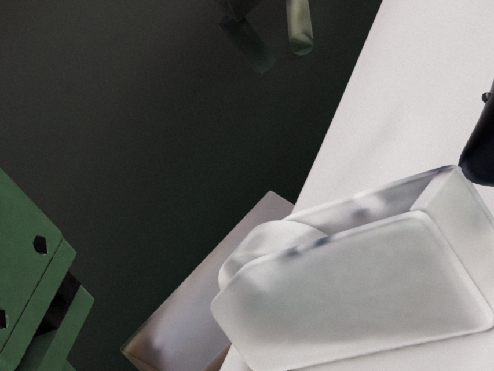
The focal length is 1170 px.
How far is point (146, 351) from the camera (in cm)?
199.1
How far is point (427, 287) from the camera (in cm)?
85.9
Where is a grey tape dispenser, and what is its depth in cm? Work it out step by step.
Pixel: (352, 287)
Edge pixels: (338, 198), (385, 350)
Span in pixels = √((385 − 338)² + (350 − 198)²) = 159 px
Real span ≈ 12.4 cm
Distance from the camera = focal length × real span / span in pixels = 1170 × 12.4 / 159 = 91.2 cm
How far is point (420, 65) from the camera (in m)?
1.24
